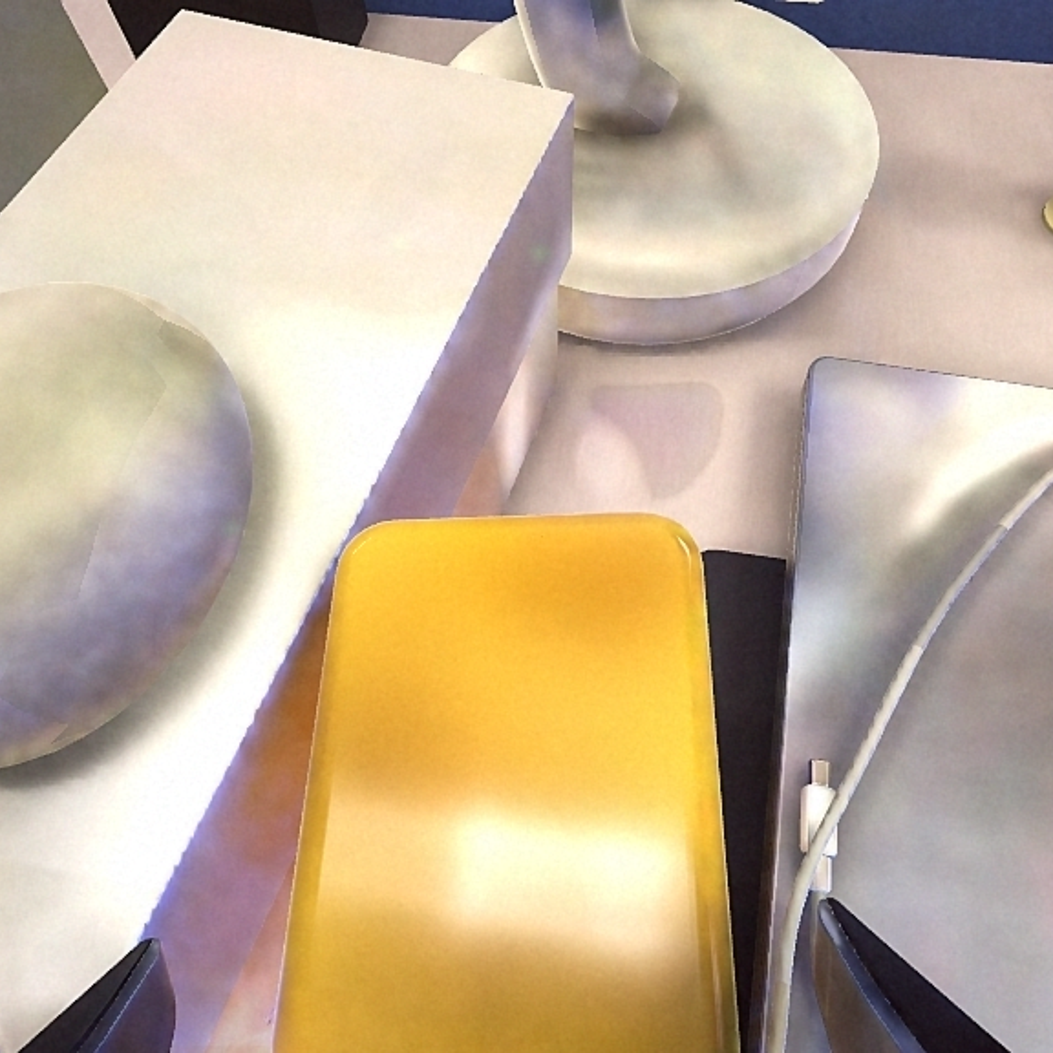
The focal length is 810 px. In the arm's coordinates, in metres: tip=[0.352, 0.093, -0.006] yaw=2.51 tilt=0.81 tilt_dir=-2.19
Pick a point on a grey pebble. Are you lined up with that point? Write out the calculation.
Grey pebble: at (57, 437)
Where the gripper would land if it went straight down: (498, 951)
Error right in the image ≈ -0.061 m
Error up in the image ≈ 0.071 m
Image right, in the arm's axes = (cos(yaw), sin(yaw)) = (cos(2.51), sin(2.51)) = (-0.807, 0.590)
Image up, in the arm's axes = (-sin(yaw), cos(yaw)) = (-0.590, -0.807)
Move = error right × image right + error up × image up = -0.061 × (-0.807, 0.590) + 0.071 × (-0.590, -0.807) = (0.007, -0.093) m
New position = tip + move = (0.352, 0.093) + (0.007, -0.093) = (0.359, 0.000) m
Length of the move = √(0.007² + (-0.093)²) = 0.093 m
Lined up (within 0.02 m)? 0.093 ≥ 0.02, so no
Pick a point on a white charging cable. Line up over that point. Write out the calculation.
White charging cable: at (823, 808)
Where the gripper would land if it went straight down: (498, 951)
Error right in the image ≈ 0.078 m
Error up in the image ≈ 0.026 m
Image right, in the arm's axes = (cos(yaw), sin(yaw)) = (cos(2.51), sin(2.51)) = (-0.807, 0.590)
Image up, in the arm's axes = (-sin(yaw), cos(yaw)) = (-0.590, -0.807)
Move = error right × image right + error up × image up = 0.078 × (-0.807, 0.590) + 0.026 × (-0.590, -0.807) = (-0.078, 0.025) m
New position = tip + move = (0.352, 0.093) + (-0.078, 0.025) = (0.274, 0.118) m
Length of the move = √((-0.078)² + 0.025²) = 0.082 m
Lined up before the move (within 0.02 m)? 0.082 ≥ 0.02, so no
